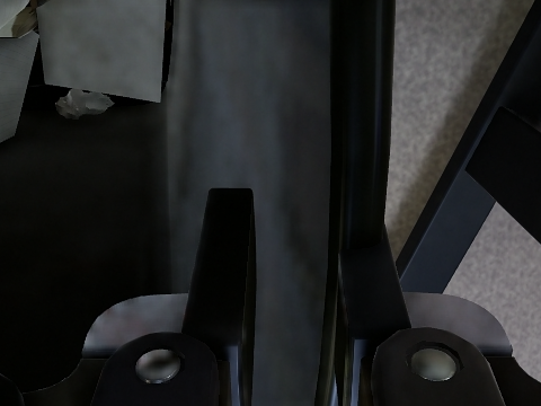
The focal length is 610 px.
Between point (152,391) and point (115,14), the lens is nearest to point (152,391).
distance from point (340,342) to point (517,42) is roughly sixty-four centimetres
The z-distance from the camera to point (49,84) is fifty-three centimetres.
